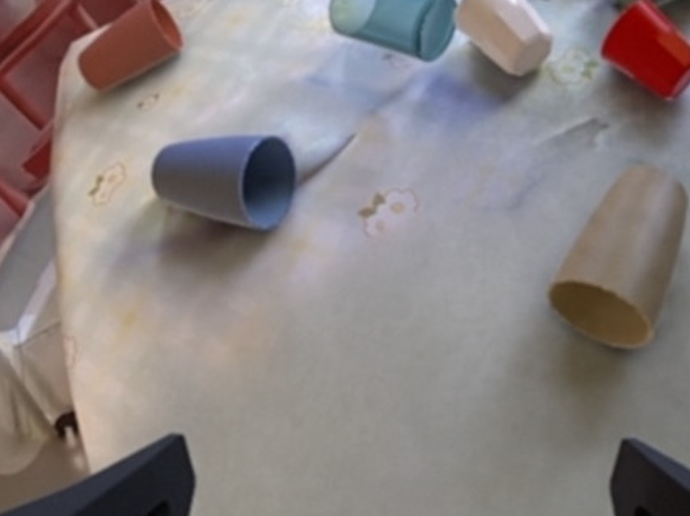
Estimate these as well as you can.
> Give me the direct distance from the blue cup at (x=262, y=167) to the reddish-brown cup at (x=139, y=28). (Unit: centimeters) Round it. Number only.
23
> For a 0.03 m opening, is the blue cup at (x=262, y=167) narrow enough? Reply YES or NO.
NO
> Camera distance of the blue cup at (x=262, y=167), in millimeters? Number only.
453
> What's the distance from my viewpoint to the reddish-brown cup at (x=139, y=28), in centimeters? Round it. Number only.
50
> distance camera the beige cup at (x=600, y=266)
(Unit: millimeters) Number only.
307
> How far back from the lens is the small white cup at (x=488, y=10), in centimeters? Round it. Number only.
42
